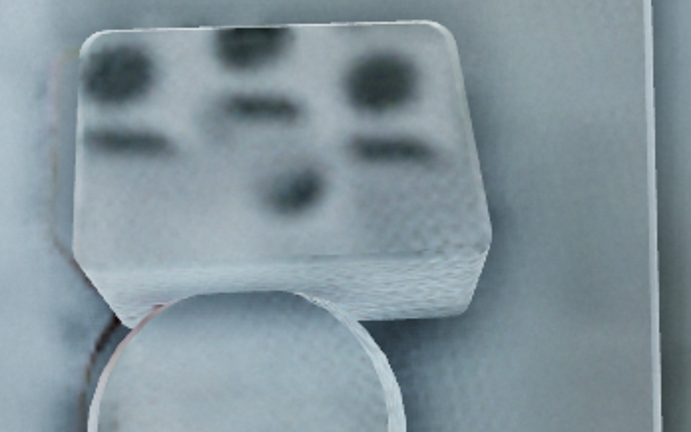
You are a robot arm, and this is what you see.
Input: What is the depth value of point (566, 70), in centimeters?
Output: The depth is 12.8 centimeters.
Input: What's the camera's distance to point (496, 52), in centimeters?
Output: That's 12.8 centimeters.
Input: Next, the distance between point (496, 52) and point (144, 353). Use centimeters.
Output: About 4.3 centimeters.
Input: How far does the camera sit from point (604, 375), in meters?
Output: 0.120 meters, roughly.
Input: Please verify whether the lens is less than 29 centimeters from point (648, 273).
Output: yep
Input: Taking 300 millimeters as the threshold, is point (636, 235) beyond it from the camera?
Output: nope
